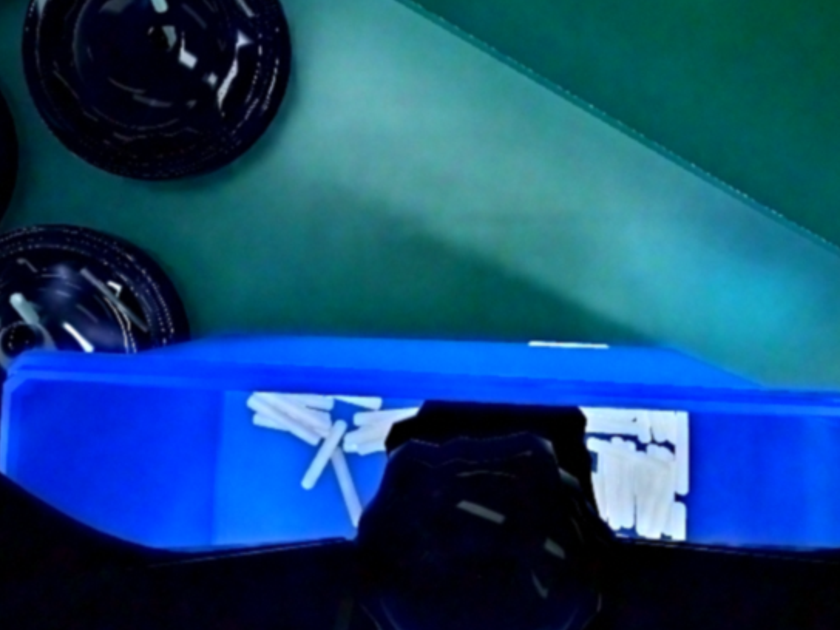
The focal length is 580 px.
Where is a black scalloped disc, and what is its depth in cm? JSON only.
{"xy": [460, 624], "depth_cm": 9.5}
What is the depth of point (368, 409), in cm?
13.9
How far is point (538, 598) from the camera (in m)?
0.09
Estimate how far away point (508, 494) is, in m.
0.09
